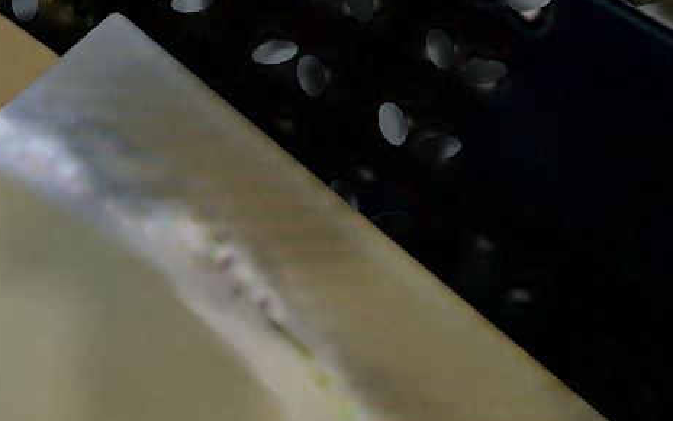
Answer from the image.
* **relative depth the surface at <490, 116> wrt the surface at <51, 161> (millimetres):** 332
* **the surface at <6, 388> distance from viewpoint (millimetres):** 125
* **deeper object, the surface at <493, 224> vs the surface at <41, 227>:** surface at <493, 224>
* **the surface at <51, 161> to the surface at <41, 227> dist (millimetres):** 8
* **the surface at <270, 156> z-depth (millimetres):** 133
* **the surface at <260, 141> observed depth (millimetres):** 133
